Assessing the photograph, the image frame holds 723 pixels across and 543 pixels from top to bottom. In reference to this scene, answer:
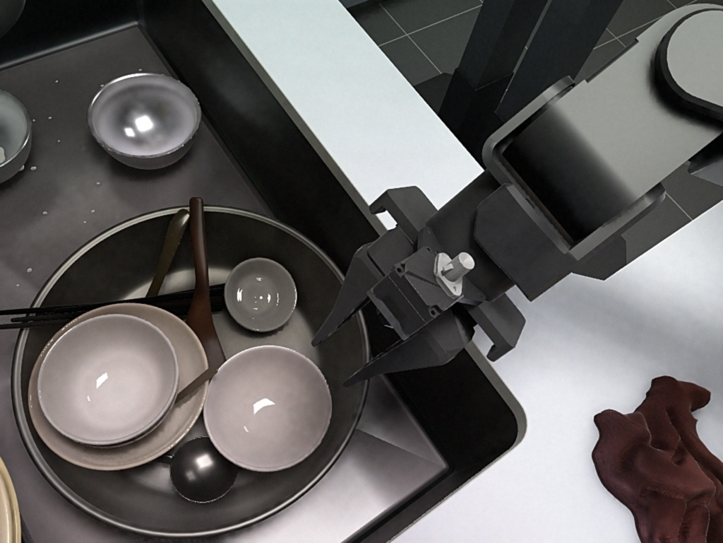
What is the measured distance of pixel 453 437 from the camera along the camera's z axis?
1.927 feet

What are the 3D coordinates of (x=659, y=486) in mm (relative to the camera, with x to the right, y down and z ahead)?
(200, 144, 423)

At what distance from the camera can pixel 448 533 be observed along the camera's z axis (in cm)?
41.2

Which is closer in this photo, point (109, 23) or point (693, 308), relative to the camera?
point (693, 308)

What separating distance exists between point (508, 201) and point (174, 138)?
0.535 meters

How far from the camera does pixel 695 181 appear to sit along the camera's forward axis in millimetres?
1725

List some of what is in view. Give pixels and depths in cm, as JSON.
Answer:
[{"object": "white bowl", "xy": [87, 391], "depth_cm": 56.9}, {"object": "small grey dish", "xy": [268, 295], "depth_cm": 65.6}]

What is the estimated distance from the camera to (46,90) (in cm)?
74.8

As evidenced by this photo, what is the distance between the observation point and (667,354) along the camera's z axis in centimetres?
49.7

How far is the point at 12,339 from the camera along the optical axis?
61.1cm

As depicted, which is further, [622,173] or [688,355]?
[688,355]

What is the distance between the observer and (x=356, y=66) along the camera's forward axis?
587 millimetres

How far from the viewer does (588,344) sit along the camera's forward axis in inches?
19.30

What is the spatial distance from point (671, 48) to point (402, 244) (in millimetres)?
147

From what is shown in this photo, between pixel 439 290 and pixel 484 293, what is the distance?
81mm

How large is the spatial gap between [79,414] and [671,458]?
476mm

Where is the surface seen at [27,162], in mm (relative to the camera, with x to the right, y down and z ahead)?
(-372, -121, 700)
